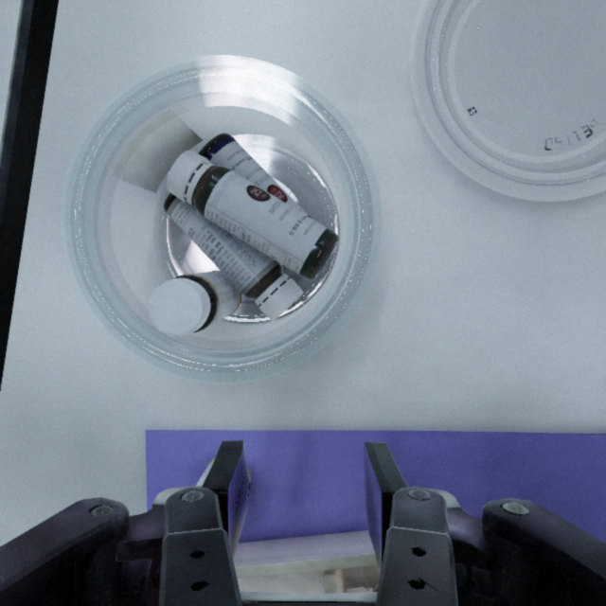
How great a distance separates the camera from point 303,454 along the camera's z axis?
0.279 metres

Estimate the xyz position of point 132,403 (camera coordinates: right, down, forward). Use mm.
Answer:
(-92, 54, 284)

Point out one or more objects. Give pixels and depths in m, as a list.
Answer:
- green banded white vial [303, 244]: 0.222 m

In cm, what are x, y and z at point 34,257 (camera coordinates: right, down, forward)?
(-14.3, -2.4, 28.0)

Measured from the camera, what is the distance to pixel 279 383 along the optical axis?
27.8 centimetres

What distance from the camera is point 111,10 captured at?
10.51 inches

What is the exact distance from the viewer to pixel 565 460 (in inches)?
10.68

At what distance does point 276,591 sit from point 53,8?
411mm

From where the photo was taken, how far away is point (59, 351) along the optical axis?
0.930 ft

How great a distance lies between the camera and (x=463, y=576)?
112mm

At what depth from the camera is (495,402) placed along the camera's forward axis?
27.3 cm

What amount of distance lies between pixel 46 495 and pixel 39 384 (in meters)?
0.062

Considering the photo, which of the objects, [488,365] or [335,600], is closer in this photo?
[335,600]

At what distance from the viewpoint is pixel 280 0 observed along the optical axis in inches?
10.32

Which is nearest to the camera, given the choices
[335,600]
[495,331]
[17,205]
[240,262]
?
[335,600]

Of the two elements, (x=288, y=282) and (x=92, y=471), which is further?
(x=92, y=471)

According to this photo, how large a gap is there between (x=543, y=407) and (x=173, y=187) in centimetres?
21.3

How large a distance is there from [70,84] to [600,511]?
35.2 centimetres
